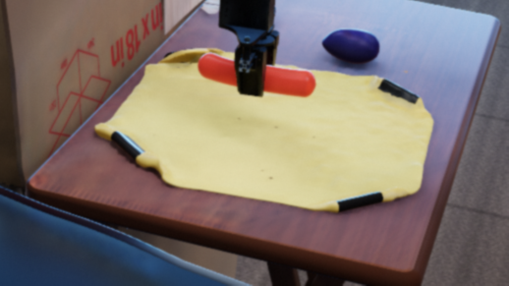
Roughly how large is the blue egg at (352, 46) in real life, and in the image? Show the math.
True span ≈ 6.1 cm
Edge pixels: (323, 46), (380, 46)
Span in pixels = 380 − 323 = 57 px
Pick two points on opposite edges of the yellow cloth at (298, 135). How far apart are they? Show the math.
True span ≈ 29.4 cm
Edge pixels: (122, 105), (425, 157)
Span in pixels = √((425 − 122)² + (157 − 105)²) = 307 px
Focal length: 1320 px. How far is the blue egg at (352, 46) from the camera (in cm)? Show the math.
Depth = focal length × true span / span in pixels = 1320 × 6.1 / 57 = 141.3 cm
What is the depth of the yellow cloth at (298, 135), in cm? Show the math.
Depth = focal length × true span / span in pixels = 1320 × 29.4 / 307 = 126.4 cm
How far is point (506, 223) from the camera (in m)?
2.743
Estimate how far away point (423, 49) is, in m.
1.490
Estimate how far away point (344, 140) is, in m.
1.251
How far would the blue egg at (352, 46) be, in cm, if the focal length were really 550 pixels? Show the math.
Depth = focal length × true span / span in pixels = 550 × 6.1 / 57 = 58.9 cm
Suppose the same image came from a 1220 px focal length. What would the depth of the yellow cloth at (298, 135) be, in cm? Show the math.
Depth = focal length × true span / span in pixels = 1220 × 29.4 / 307 = 116.8 cm
